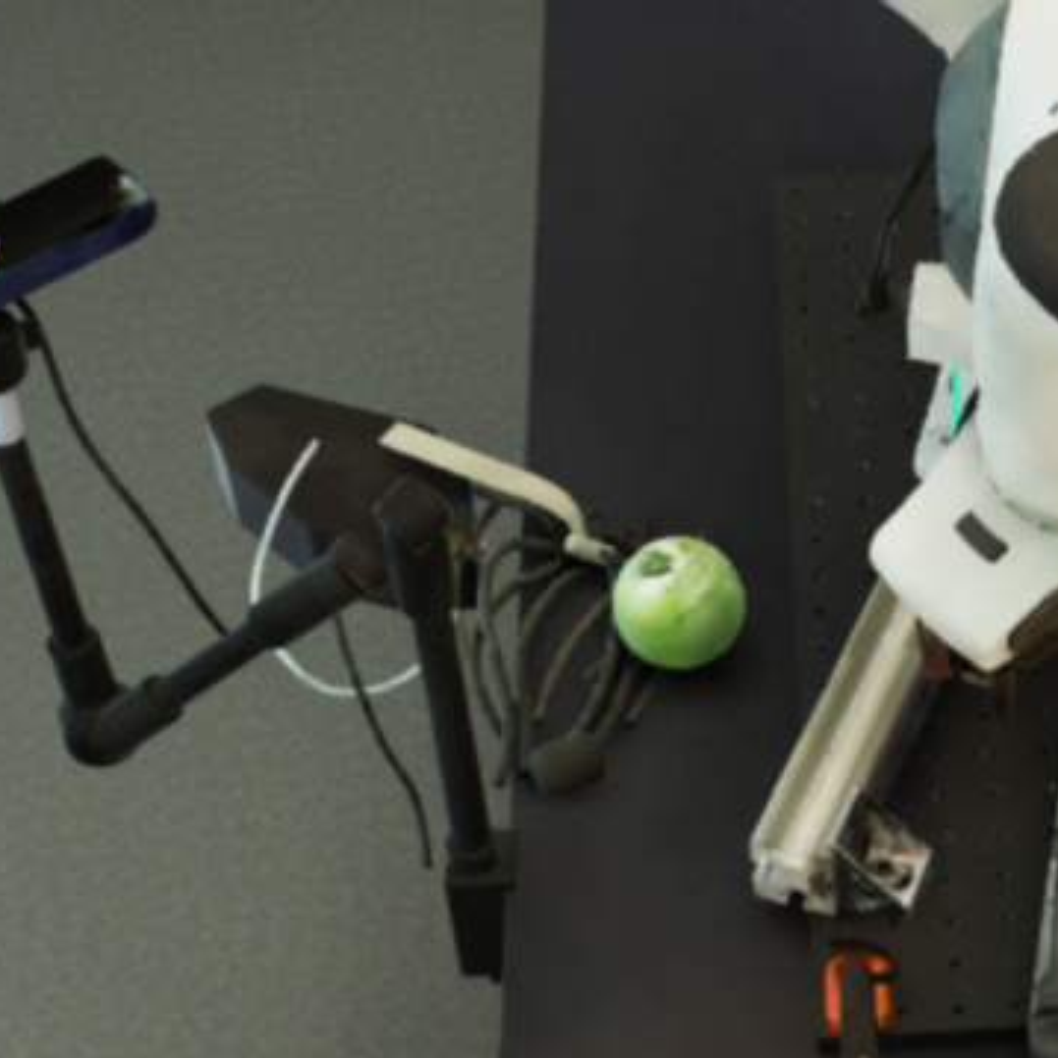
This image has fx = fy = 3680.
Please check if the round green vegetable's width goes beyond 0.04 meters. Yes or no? yes
